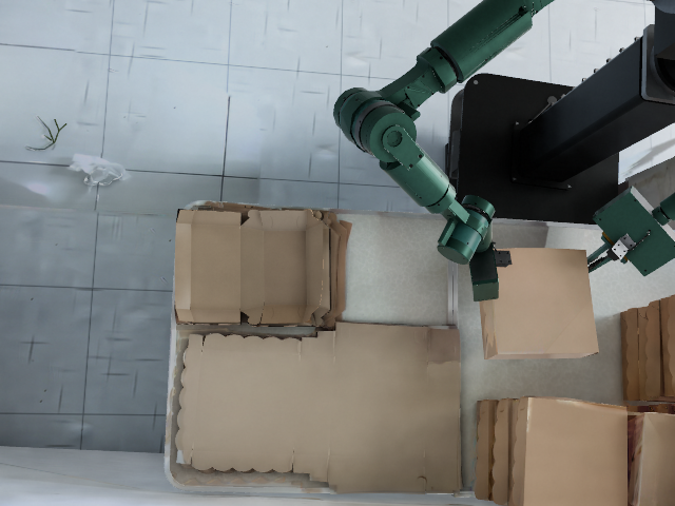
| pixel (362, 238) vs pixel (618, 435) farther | pixel (362, 238) |
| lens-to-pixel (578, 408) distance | 4.5ft |
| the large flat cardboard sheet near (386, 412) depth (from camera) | 5.0ft |
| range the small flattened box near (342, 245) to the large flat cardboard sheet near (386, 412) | 1.2ft |
